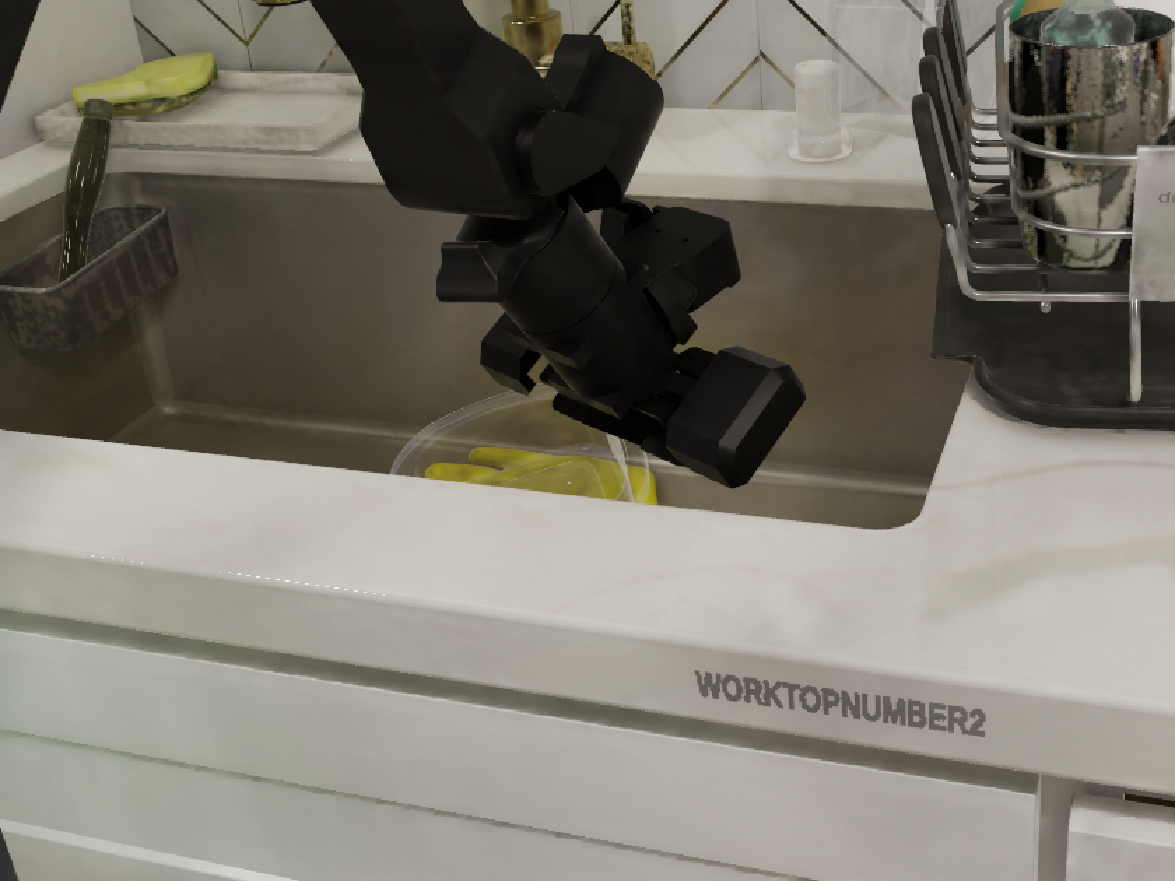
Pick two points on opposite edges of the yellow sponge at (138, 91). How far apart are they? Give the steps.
Physical span ≈ 11.5 cm
Endpoints: (77, 107), (217, 72)
Span in the image = √((217 - 77)² + (107 - 72)²) = 144 px
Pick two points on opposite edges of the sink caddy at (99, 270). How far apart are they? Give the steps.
Physical span ≈ 14.1 cm
Endpoints: (9, 330), (169, 224)
Span in the image = √((169 - 9)² + (330 - 224)²) = 192 px
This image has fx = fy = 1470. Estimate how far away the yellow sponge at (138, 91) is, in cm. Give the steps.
Depth = focal length · physical span / span in the image = 1470 · 11.5 / 144 = 117.4 cm
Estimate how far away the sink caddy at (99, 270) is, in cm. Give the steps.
Depth = focal length · physical span / span in the image = 1470 · 14.1 / 192 = 108.0 cm
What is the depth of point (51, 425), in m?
1.10
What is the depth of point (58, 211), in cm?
110.4
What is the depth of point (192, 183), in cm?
112.9
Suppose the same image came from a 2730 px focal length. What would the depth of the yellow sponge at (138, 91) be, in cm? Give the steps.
Depth = focal length · physical span / span in the image = 2730 · 11.5 / 144 = 218.0 cm
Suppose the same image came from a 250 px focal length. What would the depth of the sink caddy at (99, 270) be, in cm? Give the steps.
Depth = focal length · physical span / span in the image = 250 · 14.1 / 192 = 18.4 cm
